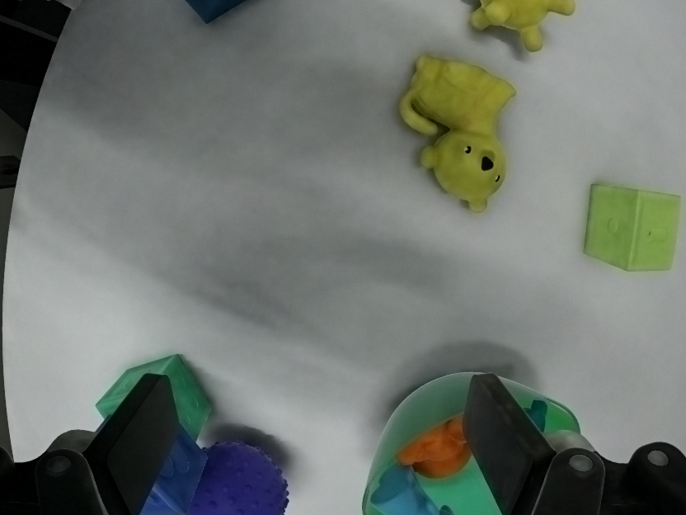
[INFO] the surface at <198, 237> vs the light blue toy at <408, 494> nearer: The light blue toy at <408, 494>
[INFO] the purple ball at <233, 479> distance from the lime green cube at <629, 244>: 12.0 inches
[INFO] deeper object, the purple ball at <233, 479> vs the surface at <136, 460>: The purple ball at <233, 479>
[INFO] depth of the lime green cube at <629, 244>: 7.8 inches
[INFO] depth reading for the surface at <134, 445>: 2.8 inches
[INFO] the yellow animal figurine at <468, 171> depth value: 7.7 inches
